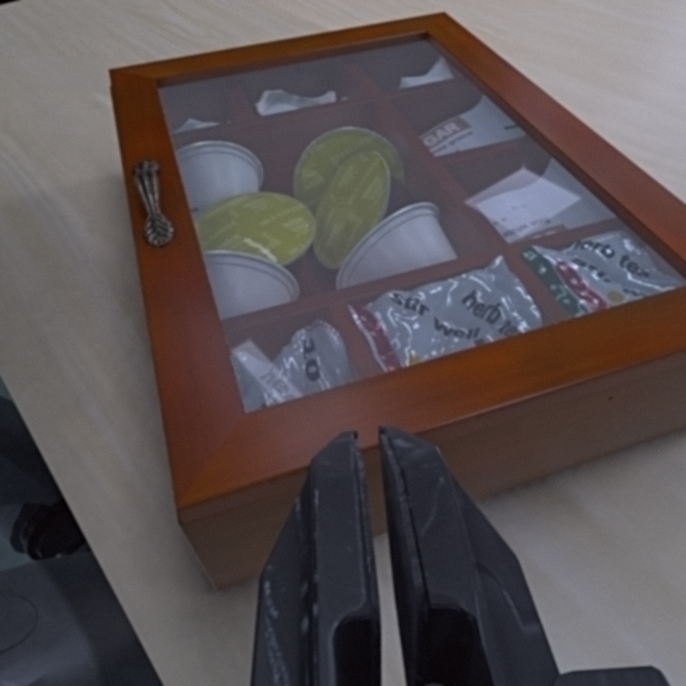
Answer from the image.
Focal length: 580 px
Relative to where the gripper currently aims, the point at (646, 121) lies 19.5cm to the right and 2.7cm up.
The lateral correction needed for the point at (116, 187) is to the left.
Using the gripper's own axes, the move from the fingertips to the point at (626, 574) is 8.5cm to the right, 7.5cm down and 2.6cm forward.
The range from the camera to the point at (646, 121) is 36.3cm.
